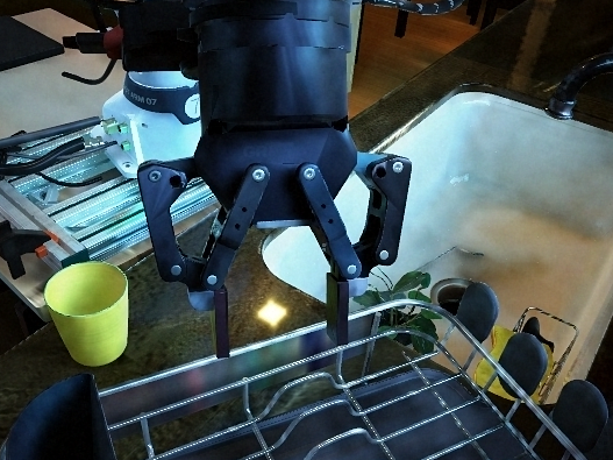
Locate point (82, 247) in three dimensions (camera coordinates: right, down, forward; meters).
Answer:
(-0.302, 0.023, 0.815)

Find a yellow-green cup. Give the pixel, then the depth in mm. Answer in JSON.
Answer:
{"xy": [82, 323], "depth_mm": 545}

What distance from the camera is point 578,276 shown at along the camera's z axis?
1.109 m

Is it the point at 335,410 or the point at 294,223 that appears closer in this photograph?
the point at 294,223

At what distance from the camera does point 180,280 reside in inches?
11.89

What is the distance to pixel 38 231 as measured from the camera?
81.8 cm

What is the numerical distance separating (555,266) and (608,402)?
21.75 inches

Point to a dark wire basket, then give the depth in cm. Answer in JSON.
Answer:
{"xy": [560, 367], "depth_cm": 73.9}

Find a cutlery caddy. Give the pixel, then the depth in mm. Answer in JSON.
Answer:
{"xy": [40, 448], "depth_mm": 402}

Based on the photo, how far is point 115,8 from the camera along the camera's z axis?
375mm

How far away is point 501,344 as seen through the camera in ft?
2.414

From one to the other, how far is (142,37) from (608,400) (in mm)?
558

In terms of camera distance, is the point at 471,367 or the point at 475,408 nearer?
the point at 475,408

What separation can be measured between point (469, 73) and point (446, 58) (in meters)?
0.080

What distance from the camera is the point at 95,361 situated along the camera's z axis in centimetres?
59.0

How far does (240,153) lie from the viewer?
0.299 metres

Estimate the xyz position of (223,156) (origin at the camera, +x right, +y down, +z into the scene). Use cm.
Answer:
(-4.0, -3.6, 29.8)

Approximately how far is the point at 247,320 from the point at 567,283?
68.4 cm

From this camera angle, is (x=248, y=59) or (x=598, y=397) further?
(x=598, y=397)

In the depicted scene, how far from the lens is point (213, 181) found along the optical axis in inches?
11.79
